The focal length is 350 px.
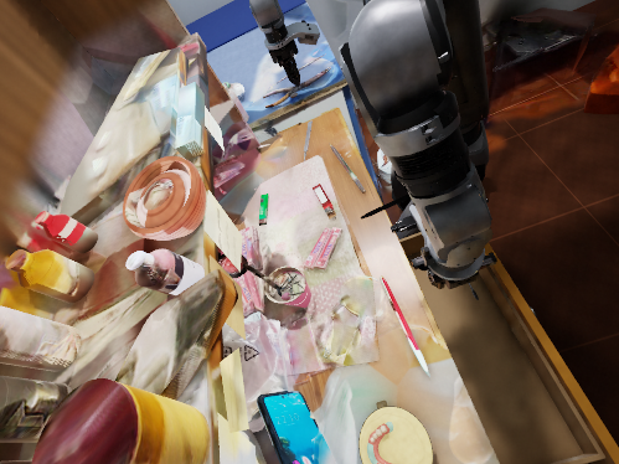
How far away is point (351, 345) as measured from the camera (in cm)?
53.4

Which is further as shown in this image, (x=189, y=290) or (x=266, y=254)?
(x=266, y=254)

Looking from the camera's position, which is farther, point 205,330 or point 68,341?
point 68,341

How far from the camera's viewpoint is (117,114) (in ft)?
1.70

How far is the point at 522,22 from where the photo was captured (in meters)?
1.60

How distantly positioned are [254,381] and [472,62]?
0.53m

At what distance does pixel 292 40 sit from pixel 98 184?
54.0cm

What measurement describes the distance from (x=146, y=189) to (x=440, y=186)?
29.6 centimetres

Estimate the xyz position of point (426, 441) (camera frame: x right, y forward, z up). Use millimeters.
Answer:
(140, 423, -252)

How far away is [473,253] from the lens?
1.160 feet

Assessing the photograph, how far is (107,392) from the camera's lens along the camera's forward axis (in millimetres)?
204

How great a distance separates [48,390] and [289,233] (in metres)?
0.45

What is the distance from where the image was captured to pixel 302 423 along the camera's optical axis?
1.500 ft

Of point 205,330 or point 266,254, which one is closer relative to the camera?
point 205,330

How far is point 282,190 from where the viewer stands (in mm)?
753

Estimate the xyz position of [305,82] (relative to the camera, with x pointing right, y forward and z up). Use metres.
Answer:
(-0.009, 0.870, 0.371)

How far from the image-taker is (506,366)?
0.53 meters

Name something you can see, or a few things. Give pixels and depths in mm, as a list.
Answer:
- smartphone [279,410]: 456 mm
- red pen [417,354]: 489 mm
- clay bowl [176,191]: 352 mm
- pink tub [276,283]: 597 mm
